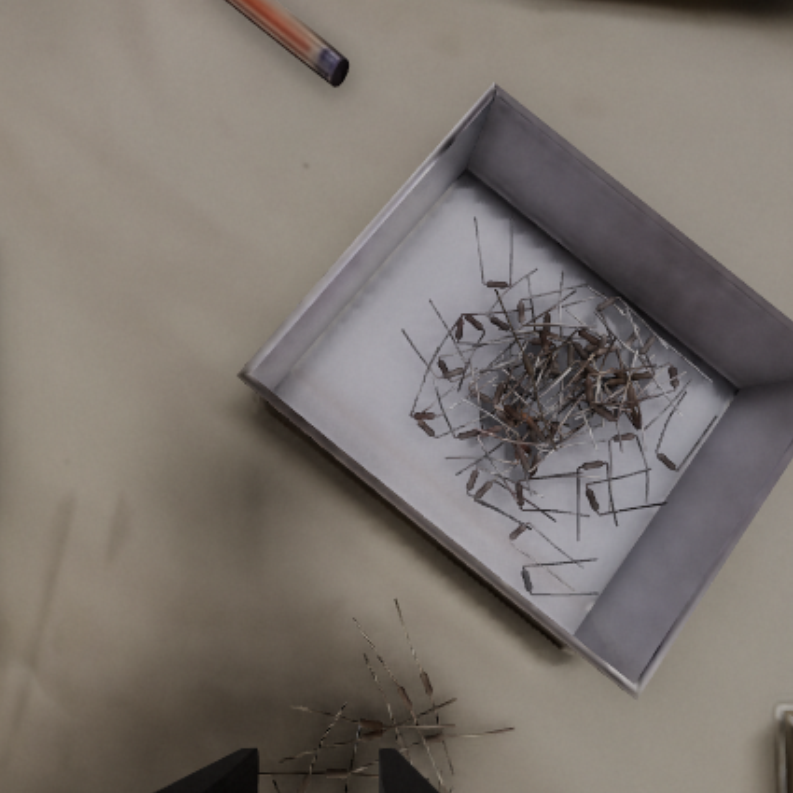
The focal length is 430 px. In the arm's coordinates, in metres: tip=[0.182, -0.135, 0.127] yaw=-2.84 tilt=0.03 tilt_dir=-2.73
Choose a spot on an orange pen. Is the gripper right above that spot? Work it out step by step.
Orange pen: at (316, 47)
Where the gripper would land: (338, 631)
Error right in the image ≈ -0.008 m
Error up in the image ≈ 0.195 m
Image right, in the arm's axes = (cos(yaw), sin(yaw)) = (cos(-2.84), sin(-2.84)) = (-0.955, -0.297)
Image up, in the arm's axes = (-sin(yaw), cos(yaw)) = (0.297, -0.955)
Move = error right × image right + error up × image up = -0.008 × (-0.955, -0.297) + 0.195 × (0.297, -0.955) = (0.066, -0.184) m
Goal = tip + move = (0.182, -0.135) + (0.066, -0.184) = (0.248, -0.319) m
Length of the move = √(0.066² + (-0.184)²) = 0.195 m
Lined up (within 0.02 m)? 0.195 ≥ 0.02, so no
